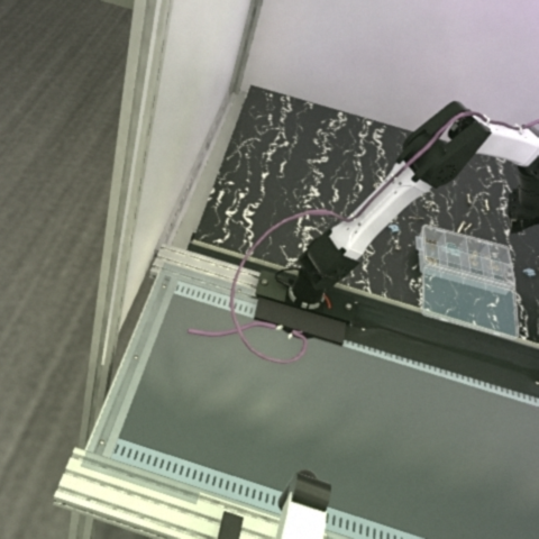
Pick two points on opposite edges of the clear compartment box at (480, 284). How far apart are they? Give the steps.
Real size ~ 20.9 cm
Edges: (420, 268), (516, 294)
Apparent size = sqrt((516 - 420)**2 + (294 - 268)**2) = 99 px
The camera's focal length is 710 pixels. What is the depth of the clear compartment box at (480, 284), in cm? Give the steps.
Depth = focal length * real size / apparent size = 710 * 20.9 / 99 = 149.9 cm
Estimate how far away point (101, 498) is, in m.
1.088
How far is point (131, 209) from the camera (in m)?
1.056
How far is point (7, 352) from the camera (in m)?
2.176
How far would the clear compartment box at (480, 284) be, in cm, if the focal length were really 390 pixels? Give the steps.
Depth = focal length * real size / apparent size = 390 * 20.9 / 99 = 82.3 cm
